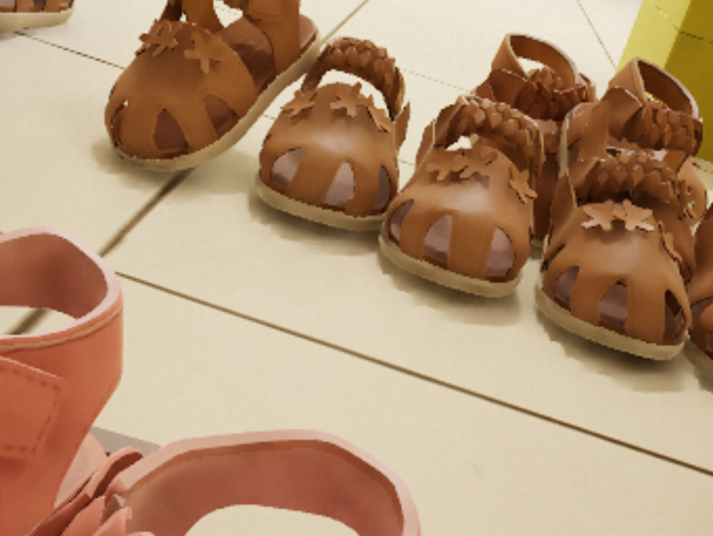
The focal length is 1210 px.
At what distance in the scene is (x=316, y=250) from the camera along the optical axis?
531 millimetres

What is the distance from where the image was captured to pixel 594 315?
1.680 ft

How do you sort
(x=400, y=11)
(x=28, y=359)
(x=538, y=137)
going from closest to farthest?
1. (x=28, y=359)
2. (x=538, y=137)
3. (x=400, y=11)

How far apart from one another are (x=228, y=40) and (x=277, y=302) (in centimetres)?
21.3

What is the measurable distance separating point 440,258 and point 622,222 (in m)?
0.08

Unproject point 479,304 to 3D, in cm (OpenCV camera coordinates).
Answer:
(5.4, 1.6, 53.0)

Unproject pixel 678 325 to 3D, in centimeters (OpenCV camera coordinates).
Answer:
(14.4, 2.6, 53.9)

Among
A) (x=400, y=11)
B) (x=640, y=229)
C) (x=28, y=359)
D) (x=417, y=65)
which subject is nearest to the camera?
(x=28, y=359)

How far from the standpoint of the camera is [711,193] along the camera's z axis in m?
0.92

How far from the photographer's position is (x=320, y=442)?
0.742 feet

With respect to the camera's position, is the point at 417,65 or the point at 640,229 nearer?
the point at 640,229

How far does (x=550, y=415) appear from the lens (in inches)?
17.40

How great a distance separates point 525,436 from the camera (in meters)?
0.42

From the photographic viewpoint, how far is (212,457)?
21.9 cm

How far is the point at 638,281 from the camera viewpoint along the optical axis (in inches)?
19.93

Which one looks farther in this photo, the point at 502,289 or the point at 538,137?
the point at 538,137

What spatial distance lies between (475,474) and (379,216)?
207 millimetres

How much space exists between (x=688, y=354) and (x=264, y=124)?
28.8cm

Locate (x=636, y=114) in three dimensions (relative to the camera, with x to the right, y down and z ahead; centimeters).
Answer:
(13.6, -7.5, 58.5)

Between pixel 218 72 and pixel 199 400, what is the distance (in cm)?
22.7

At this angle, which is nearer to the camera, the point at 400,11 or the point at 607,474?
the point at 607,474

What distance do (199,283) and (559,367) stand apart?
0.490 ft

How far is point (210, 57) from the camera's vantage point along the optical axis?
55.4cm
